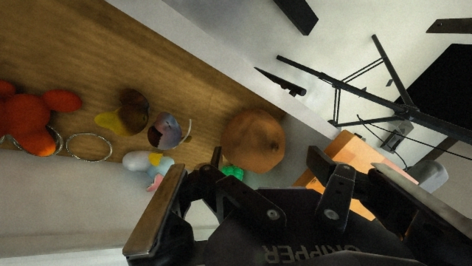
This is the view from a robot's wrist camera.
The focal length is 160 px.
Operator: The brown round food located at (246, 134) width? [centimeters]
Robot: 7.4
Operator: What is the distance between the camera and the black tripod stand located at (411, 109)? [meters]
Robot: 0.512
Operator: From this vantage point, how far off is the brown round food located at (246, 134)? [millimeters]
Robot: 163
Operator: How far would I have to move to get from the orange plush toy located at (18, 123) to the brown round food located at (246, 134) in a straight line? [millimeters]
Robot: 176
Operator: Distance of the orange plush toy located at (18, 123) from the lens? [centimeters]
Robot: 11.2
